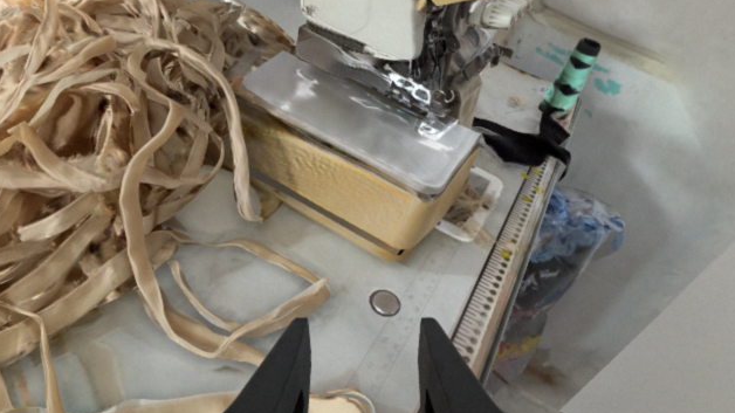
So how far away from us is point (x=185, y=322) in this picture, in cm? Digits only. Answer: 33.3
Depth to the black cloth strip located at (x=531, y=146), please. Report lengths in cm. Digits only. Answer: 63.0
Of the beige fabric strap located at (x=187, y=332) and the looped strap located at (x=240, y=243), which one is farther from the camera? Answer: looped strap
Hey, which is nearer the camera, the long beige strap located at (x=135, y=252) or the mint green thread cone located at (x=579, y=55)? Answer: long beige strap
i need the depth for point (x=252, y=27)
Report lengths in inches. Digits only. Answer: 20.0
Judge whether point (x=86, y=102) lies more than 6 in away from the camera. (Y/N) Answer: Y
